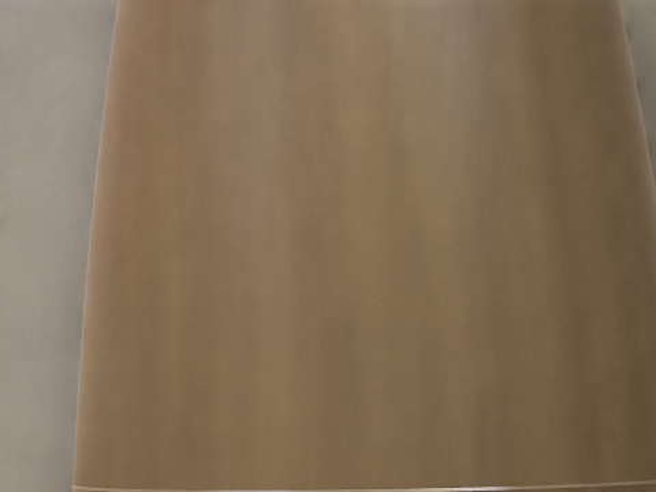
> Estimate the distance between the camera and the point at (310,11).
87 millimetres
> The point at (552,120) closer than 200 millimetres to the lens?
yes
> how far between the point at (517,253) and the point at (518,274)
2 millimetres
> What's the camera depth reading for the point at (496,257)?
81 millimetres
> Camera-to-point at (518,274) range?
81 millimetres
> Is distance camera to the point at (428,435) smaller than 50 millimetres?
no
